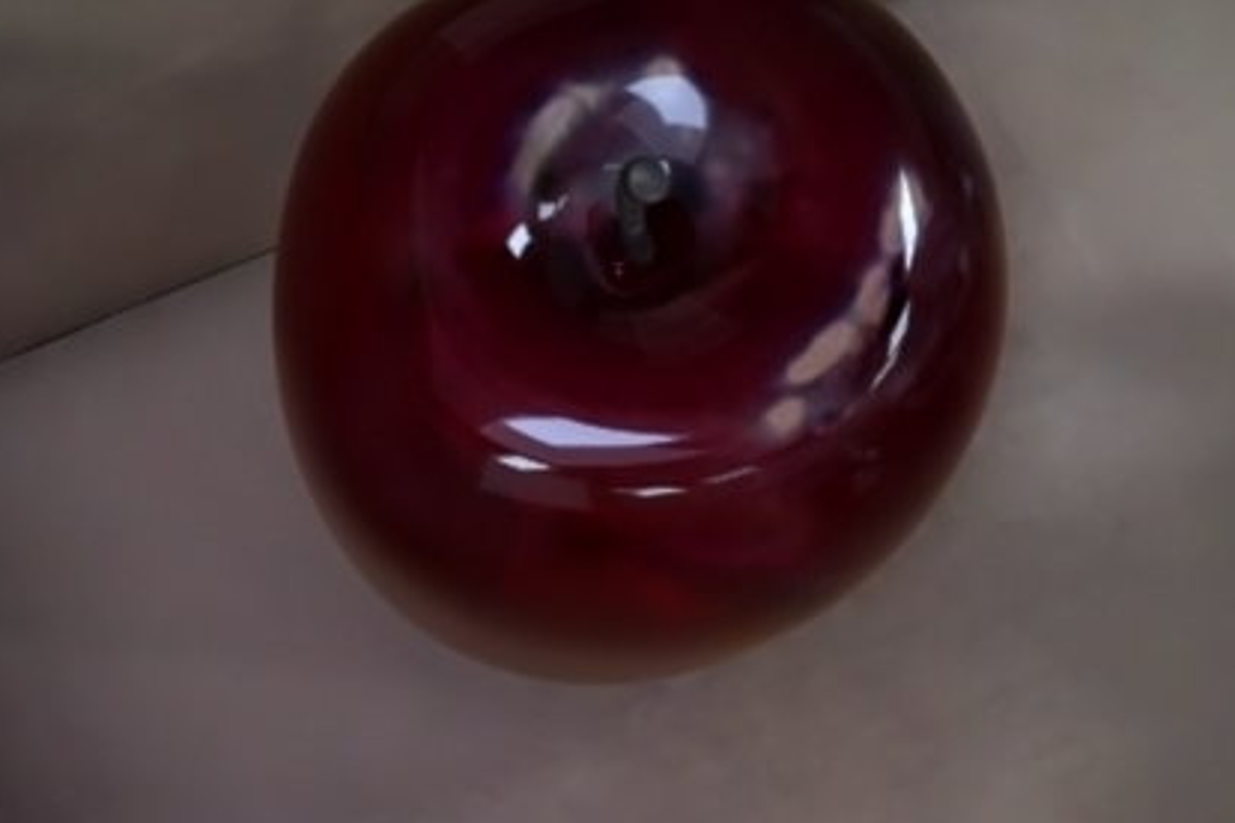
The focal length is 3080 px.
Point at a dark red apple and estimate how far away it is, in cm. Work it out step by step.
Pixel: (571, 174)
Edges: (278, 379), (1004, 233)
Apparent size = sqrt((1004 - 278)**2 + (379 - 233)**2) = 741 px
True size ~ 7.5 cm
Depth = focal length * true size / apparent size = 3080 * 7.5 / 741 = 31.2 cm
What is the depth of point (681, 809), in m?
0.357
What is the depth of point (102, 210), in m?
0.368
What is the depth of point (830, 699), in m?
0.363
